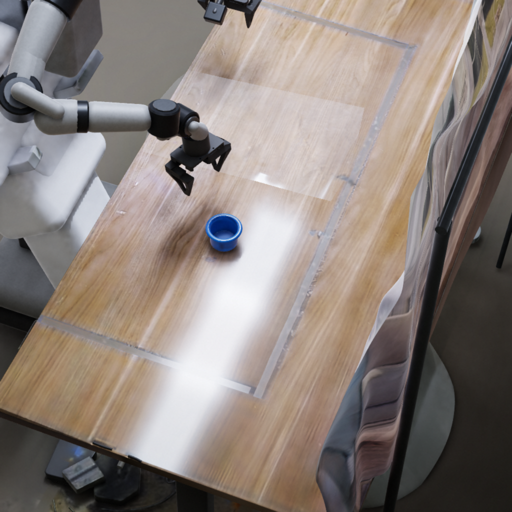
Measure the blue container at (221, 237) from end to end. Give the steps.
True size: about 8.0 cm
Opposite edges: (215, 249), (229, 214)
Size in the image = sqrt((229 - 215)^2 + (249 - 214)^2) = 38 px
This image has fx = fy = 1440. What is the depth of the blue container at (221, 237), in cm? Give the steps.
Distance from the camera = focal length * true size / size in the image = 1440 * 8.0 / 38 = 303.2 cm
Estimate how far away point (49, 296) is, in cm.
381.1
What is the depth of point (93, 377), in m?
2.863
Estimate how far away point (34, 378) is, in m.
2.860
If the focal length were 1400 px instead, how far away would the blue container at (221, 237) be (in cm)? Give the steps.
Distance from the camera = focal length * true size / size in the image = 1400 * 8.0 / 38 = 294.7 cm
